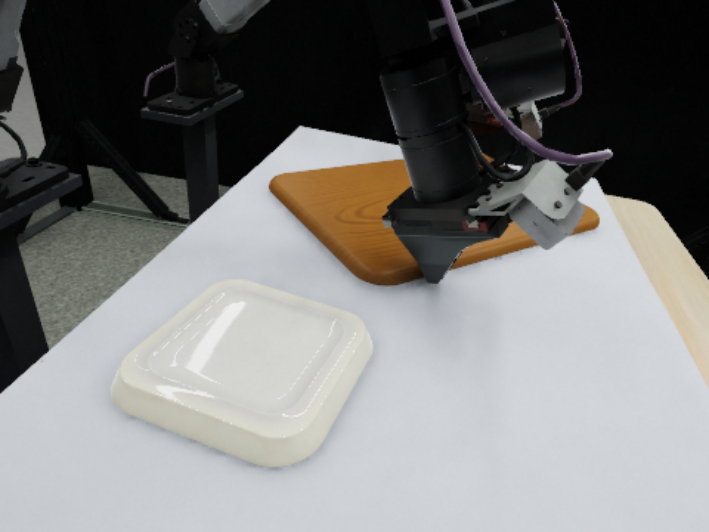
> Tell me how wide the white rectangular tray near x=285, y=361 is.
14.5 centimeters.
